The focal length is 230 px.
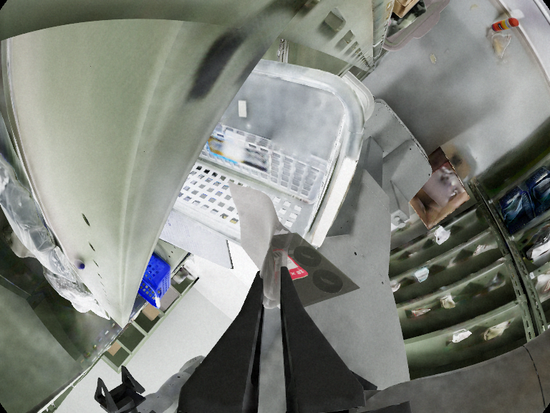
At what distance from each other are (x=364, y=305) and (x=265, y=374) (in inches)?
9.59

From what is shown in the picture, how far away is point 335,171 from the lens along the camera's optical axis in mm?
189

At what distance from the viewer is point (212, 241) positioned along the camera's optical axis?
1.569ft

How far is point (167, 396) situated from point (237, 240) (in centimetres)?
62.2

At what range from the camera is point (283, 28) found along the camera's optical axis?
0.148 ft

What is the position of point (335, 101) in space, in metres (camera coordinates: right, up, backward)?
(0.070, 0.122, -0.245)

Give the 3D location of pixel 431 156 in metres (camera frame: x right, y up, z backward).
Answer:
(1.028, 0.327, -1.267)

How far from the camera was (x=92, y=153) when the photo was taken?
0.055 m

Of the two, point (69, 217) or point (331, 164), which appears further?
point (331, 164)

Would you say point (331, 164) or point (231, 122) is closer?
point (331, 164)

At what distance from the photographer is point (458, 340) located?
65.9cm

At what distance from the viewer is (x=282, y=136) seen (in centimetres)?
29.8

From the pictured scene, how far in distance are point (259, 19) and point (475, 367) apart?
0.905 feet

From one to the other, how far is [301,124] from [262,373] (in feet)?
1.001

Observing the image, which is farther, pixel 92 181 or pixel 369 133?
pixel 369 133

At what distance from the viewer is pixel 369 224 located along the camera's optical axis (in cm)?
55.6

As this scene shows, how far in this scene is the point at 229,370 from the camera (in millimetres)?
59
